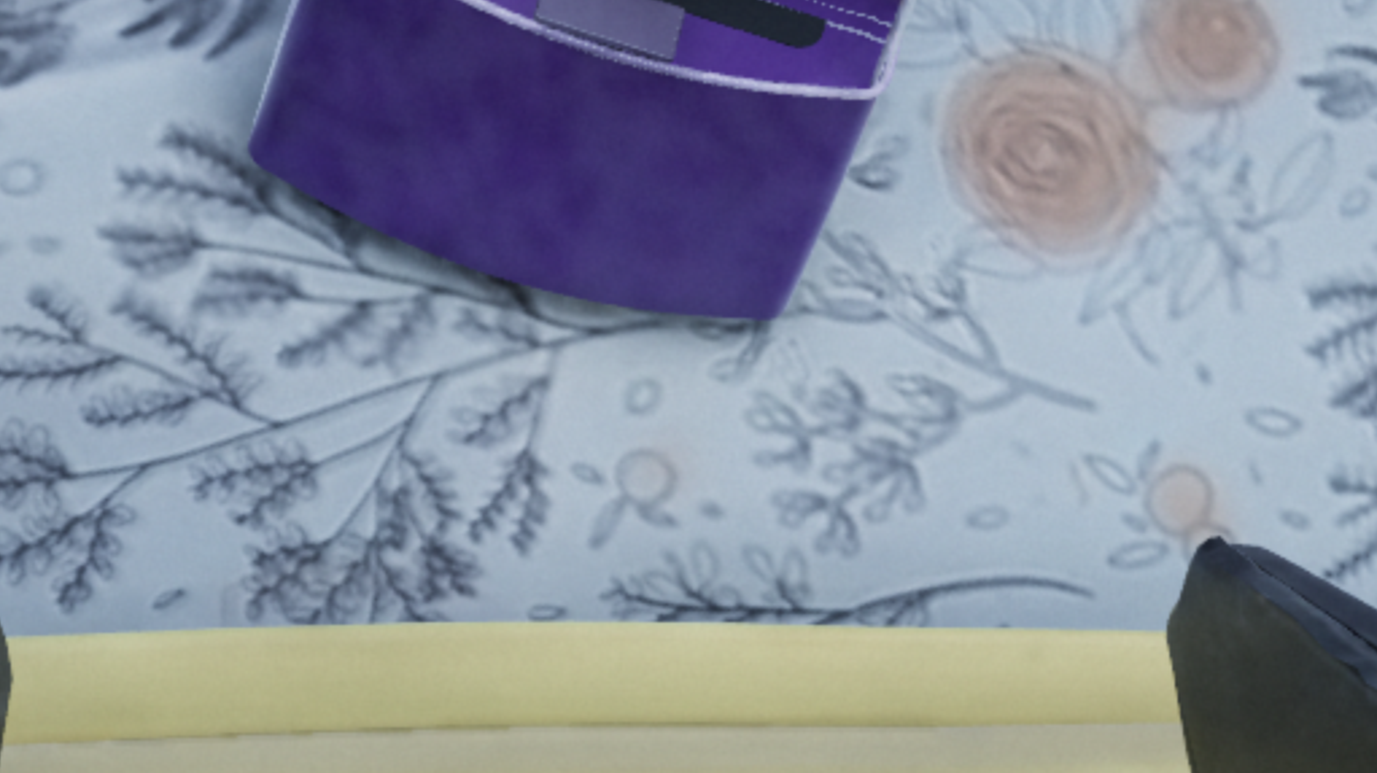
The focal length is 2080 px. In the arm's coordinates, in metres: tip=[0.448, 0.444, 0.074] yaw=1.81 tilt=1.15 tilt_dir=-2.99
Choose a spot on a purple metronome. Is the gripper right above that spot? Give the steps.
Purple metronome: at (467, 87)
Going straight down, the gripper lands at: (425, 694)
Gap right in the image ~ 0.011 m
Gap up in the image ~ 0.090 m
Image right, in the arm's axes = (cos(yaw), sin(yaw)) = (cos(1.81), sin(1.81)) = (-0.237, 0.972)
Image up, in the arm's axes = (-sin(yaw), cos(yaw)) = (-0.972, -0.237)
Move = gap right * image right + gap up * image up = 0.011 * (-0.237, 0.972) + 0.090 * (-0.972, -0.237) = (-0.090, -0.011) m
Goal = tip + move = (0.448, 0.444) + (-0.090, -0.011) = (0.358, 0.433) m
Length of the move = sqrt((-0.090)**2 + (-0.011)**2) = 0.091 m
Lined up (within 0.02 m)? 0.091 >= 0.02, so no
